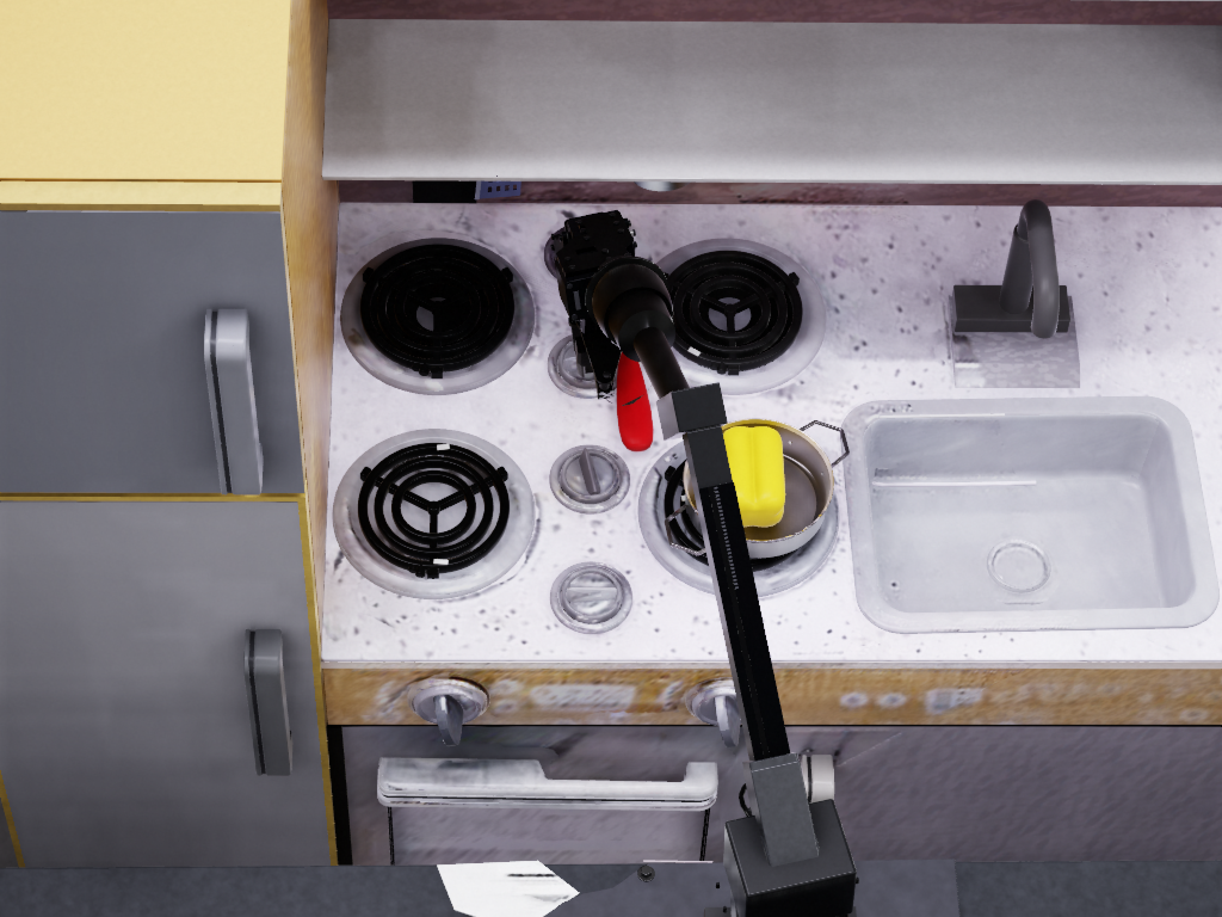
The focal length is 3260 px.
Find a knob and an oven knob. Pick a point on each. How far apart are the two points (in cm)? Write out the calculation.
Knob: at (591, 597), depth ~ 215.4 cm
Oven knob: at (456, 703), depth ~ 216.6 cm
Difference in the image plane ~ 11.5 cm
Depth difference = 216.6 - 215.4 = 1.2 cm
Total distance = sqrt(difference in the image plane**2 + depth difference**2) = sqrt(11.5**2 + 1.2**2) = 11.6 cm
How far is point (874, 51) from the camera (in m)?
2.18
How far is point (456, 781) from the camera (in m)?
2.23
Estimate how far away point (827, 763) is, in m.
2.25
